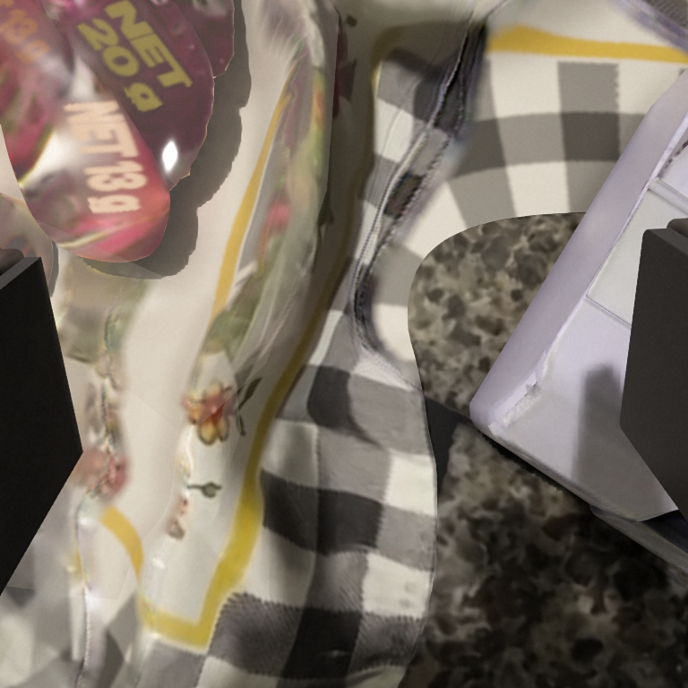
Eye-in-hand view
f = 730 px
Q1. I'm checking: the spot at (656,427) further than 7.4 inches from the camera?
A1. nope

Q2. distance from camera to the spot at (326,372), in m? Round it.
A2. about 0.23 meters

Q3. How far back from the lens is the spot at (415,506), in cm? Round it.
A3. about 22 centimeters

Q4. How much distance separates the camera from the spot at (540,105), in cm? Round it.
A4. about 25 centimeters

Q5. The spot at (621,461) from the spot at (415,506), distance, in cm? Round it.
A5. about 7 centimeters

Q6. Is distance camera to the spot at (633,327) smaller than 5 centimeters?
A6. nope

